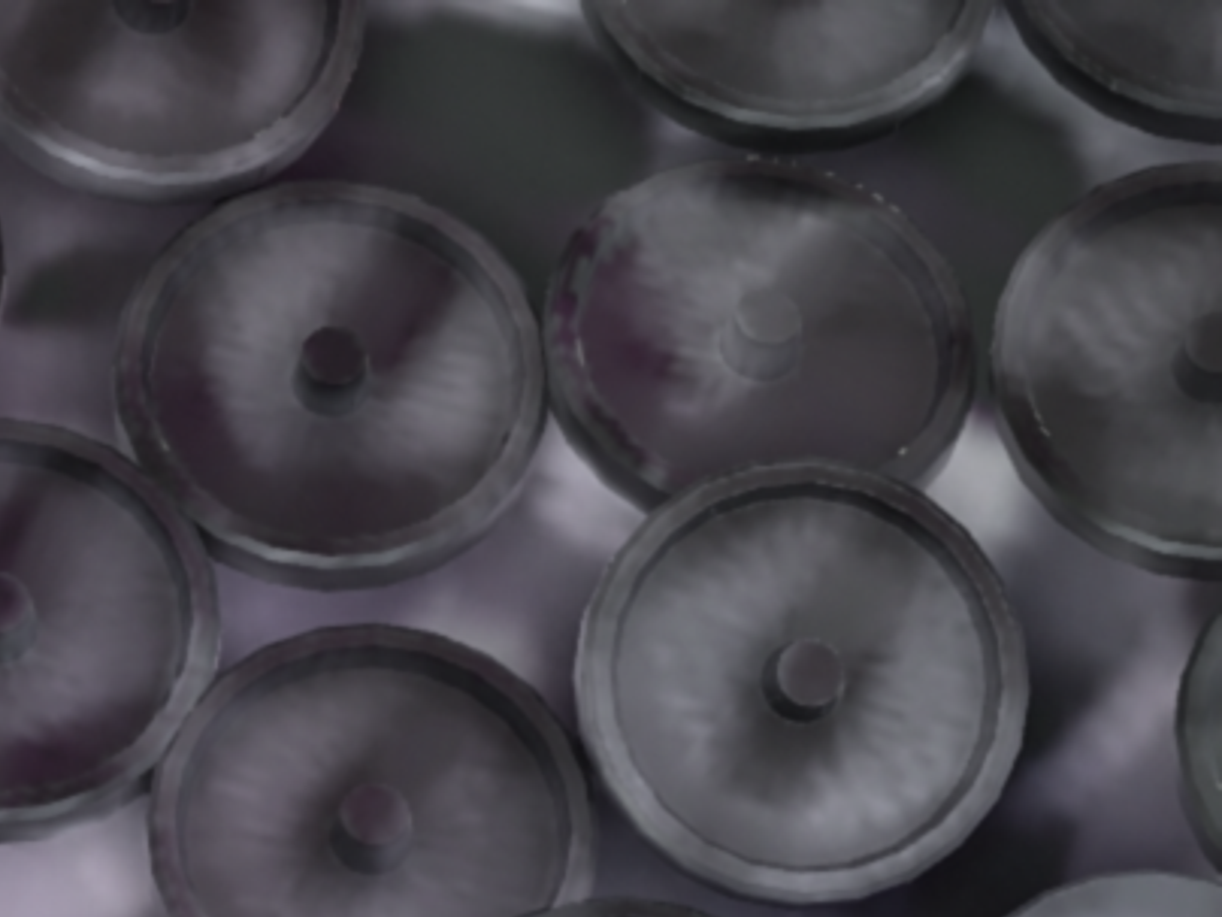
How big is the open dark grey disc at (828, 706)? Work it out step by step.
Real size ≈ 3.4 cm
Edges: (627, 538), (973, 827)
Size in the image = √((973 − 627)² + (827 − 538)²) = 451 px
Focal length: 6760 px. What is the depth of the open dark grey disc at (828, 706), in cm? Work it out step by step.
Distance from the camera = focal length × real size ÷ size in the image = 6760 × 3.4 ÷ 451 = 51.0 cm
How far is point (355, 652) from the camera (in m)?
0.521
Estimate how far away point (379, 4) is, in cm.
55.1
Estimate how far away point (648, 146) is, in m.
0.547
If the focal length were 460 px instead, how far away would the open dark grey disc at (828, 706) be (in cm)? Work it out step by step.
Distance from the camera = focal length × real size ÷ size in the image = 460 × 3.4 ÷ 451 = 3.5 cm
